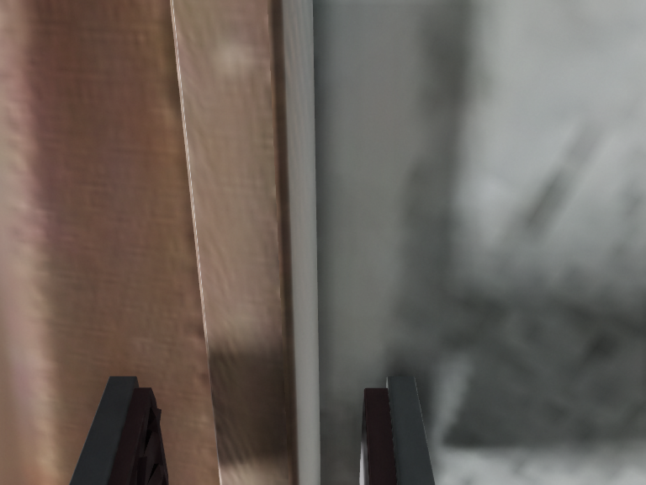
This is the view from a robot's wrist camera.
distance camera the surface at column 51, row 108
I need it in meters. Format: JSON
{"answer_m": 0.092}
is the surface at column 141, row 59 behind the surface at column 85, row 430 depth-wise
Format: JSON
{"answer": false}
Please tell me the depth of the surface at column 256, row 211 as seen from the camera. I need it in meters. Format: JSON
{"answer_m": 0.085}
Compute the depth of the surface at column 152, row 25 in camera coordinates. I need it in meters. Format: JSON
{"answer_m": 0.085}
How far is the surface at column 122, row 379 from where the picture was taken in meters? Format: JSON
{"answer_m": 0.096}
What's the depth of the surface at column 118, row 64 in this frame in meters? Format: JSON
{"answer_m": 0.088}
